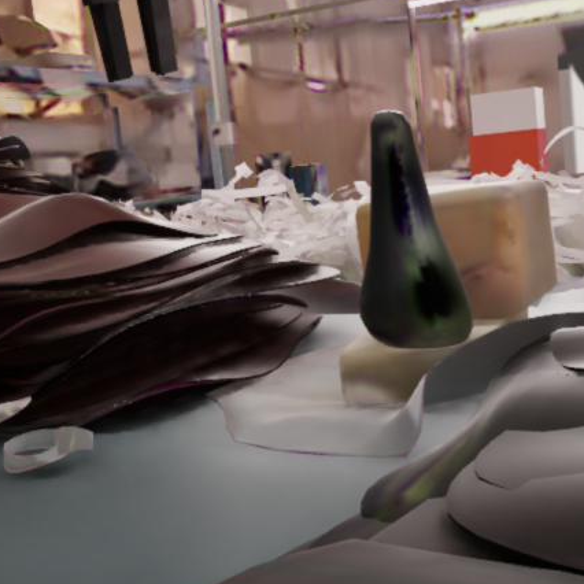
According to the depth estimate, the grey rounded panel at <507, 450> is 32.4cm from the camera.
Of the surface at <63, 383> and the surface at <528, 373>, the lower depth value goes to the surface at <528, 373>.
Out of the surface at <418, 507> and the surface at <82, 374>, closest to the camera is the surface at <418, 507>.
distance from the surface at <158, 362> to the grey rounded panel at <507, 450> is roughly 32.2cm
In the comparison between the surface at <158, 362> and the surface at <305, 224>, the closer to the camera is the surface at <158, 362>.
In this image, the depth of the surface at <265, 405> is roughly 51.8cm.
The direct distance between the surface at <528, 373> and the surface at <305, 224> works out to 61.0cm.
